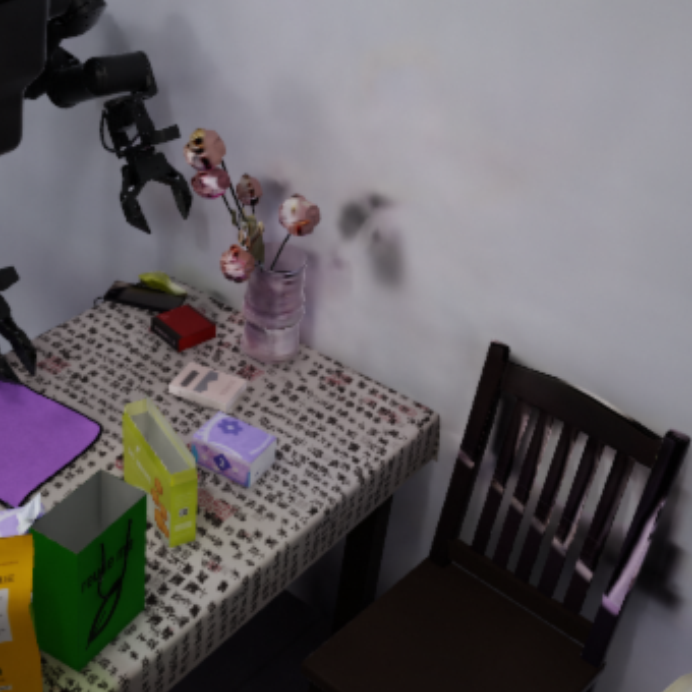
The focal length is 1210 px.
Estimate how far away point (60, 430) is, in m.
2.290
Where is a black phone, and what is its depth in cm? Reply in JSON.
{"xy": [112, 294], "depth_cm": 267.8}
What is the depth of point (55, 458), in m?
2.222
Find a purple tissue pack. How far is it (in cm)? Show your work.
Pixel: (253, 446)
Edge pixels: (197, 431), (270, 466)
Size in the image = sqrt((270 - 197)^2 + (466 - 431)^2) = 81 px
Physical size: about 15.0 cm
Distance = focal length * physical size / size in the image = 1210 * 15.0 / 81 = 224.1 cm
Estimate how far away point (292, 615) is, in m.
2.953
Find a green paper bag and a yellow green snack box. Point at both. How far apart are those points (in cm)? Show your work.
Green paper bag: pixel (86, 540), depth: about 187.9 cm
Yellow green snack box: pixel (151, 434), depth: about 214.7 cm
Gap in the image plane: about 16.5 cm
Depth gap = 214.7 - 187.9 = 26.8 cm
Straight-line distance = sqrt(gap in the image plane^2 + depth gap^2) = sqrt(16.5^2 + 26.8^2) = 31.5 cm
